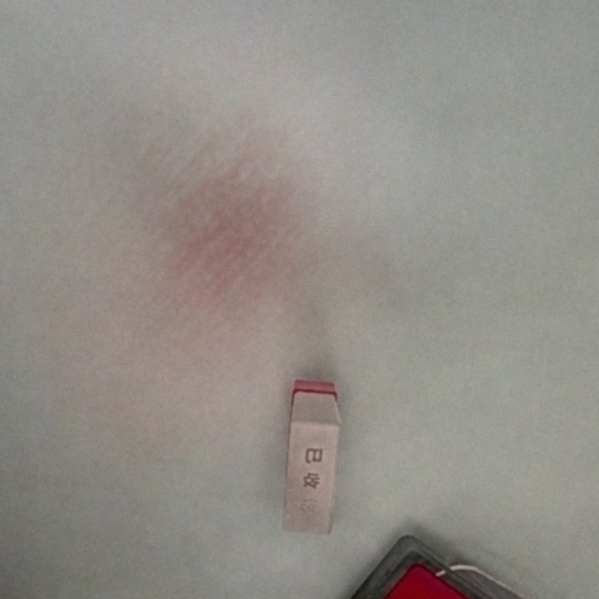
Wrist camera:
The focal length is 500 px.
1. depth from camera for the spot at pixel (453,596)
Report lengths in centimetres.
18.9
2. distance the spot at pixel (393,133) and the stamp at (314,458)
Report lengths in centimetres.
12.8
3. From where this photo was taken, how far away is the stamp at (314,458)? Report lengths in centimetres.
13.7
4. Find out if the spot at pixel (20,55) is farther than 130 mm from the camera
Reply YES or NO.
YES
